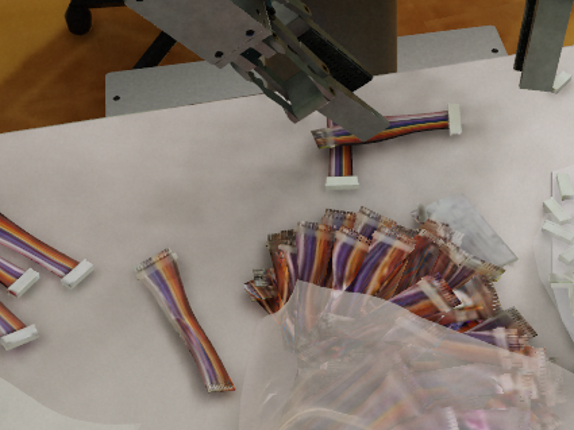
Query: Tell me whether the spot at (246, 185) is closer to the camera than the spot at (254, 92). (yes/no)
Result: yes
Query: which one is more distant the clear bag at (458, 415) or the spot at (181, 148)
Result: the spot at (181, 148)
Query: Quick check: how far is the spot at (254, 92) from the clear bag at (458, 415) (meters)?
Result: 1.040 metres
